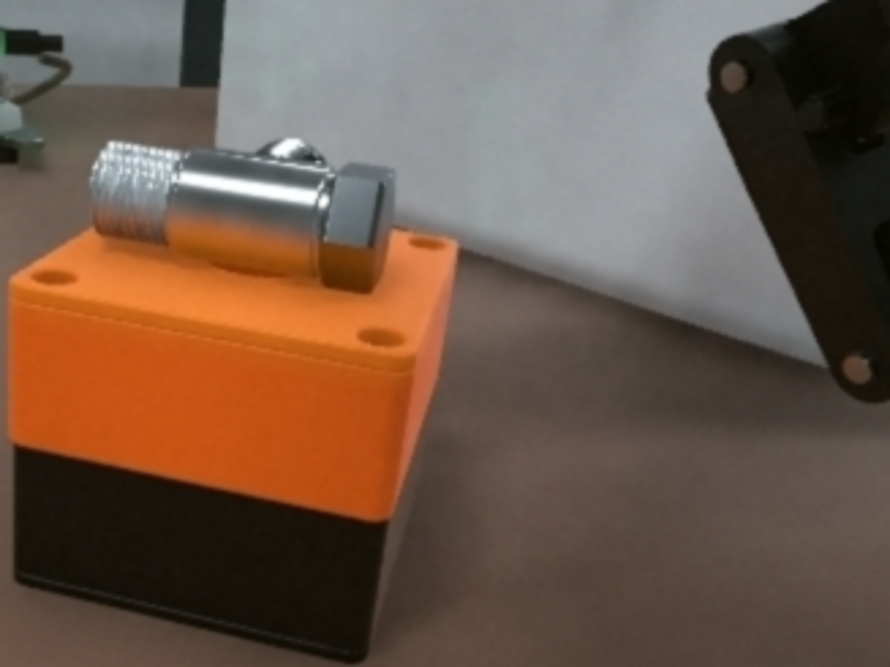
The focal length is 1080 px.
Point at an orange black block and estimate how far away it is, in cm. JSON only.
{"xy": [251, 447], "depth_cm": 19.3}
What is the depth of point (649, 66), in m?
0.382
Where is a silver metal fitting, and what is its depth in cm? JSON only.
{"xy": [314, 213], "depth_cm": 19.8}
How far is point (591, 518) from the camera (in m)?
0.266
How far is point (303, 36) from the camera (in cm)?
48.4
